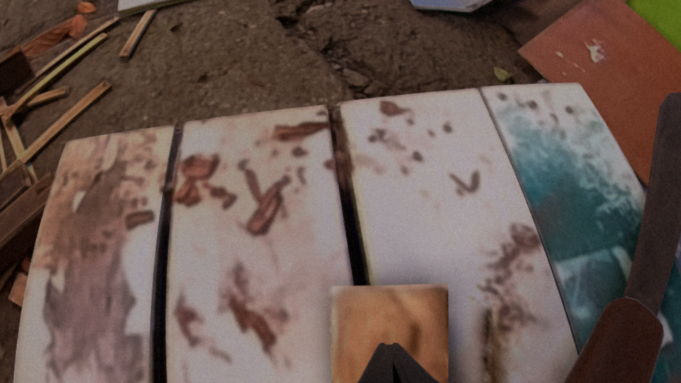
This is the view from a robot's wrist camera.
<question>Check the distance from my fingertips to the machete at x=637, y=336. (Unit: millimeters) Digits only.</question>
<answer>99</answer>
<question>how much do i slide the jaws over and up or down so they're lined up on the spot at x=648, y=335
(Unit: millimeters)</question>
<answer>right 104 / down 18</answer>
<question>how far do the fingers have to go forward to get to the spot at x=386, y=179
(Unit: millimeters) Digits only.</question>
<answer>96</answer>
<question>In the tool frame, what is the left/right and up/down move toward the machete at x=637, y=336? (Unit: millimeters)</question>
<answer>right 97 / down 17</answer>
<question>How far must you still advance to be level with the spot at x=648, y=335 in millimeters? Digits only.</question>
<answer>7</answer>
